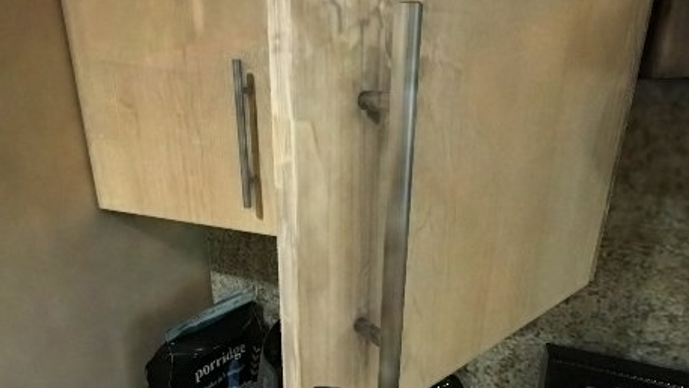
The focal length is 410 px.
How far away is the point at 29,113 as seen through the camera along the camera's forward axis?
2.085ft

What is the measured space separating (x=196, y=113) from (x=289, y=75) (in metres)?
0.496

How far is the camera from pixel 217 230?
1049 millimetres

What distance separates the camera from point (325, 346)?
229 mm

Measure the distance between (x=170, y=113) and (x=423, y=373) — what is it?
0.547 meters

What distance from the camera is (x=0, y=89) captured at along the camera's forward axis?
1.955 ft

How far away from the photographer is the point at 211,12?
57.8 cm

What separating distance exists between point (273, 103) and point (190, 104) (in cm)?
48.7

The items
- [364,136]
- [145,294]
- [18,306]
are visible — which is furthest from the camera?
[145,294]

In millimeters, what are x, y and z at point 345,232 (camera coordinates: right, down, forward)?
(-1, 21, 220)

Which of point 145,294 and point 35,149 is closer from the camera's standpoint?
point 35,149

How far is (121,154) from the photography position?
70.6 cm

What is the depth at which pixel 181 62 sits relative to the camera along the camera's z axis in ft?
2.018

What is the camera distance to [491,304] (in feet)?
1.137

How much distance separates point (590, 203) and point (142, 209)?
0.681 metres

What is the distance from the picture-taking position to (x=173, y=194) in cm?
68.4

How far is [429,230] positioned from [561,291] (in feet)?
0.846

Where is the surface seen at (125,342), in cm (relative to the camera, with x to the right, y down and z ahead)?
(-47.7, 32.2, 84.4)

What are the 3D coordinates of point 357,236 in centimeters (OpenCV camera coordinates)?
(0.6, 2.4, 22.7)

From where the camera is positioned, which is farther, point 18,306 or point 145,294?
point 145,294

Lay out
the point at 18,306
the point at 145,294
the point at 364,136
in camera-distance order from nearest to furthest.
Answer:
the point at 364,136 → the point at 18,306 → the point at 145,294

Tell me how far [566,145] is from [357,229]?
24.2cm
